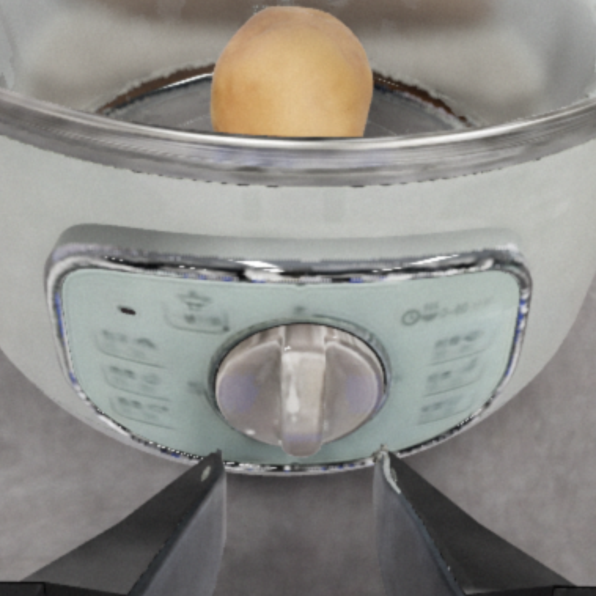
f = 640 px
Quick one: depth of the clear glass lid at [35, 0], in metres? The camera is 0.135 metres from the clear glass lid at [35, 0].
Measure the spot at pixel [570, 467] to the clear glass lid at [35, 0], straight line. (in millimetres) Close to 219 millimetres.
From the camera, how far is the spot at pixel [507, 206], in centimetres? Roughly 13.8 centimetres from the viewpoint.
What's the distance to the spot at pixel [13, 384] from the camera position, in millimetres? Roughly 251 millimetres.
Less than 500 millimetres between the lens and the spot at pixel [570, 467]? yes
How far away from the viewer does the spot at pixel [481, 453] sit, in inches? The depth is 9.2 inches.
